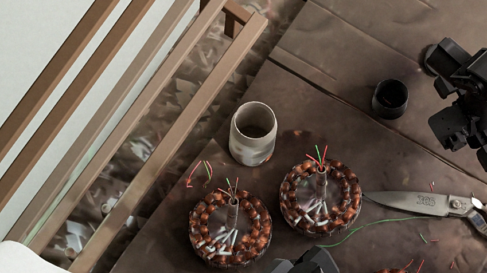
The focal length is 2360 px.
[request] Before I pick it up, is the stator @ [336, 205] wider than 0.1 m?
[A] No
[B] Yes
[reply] B
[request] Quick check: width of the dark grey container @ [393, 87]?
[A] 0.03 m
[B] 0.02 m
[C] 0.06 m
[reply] C
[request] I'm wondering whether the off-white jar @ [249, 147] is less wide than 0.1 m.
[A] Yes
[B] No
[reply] A
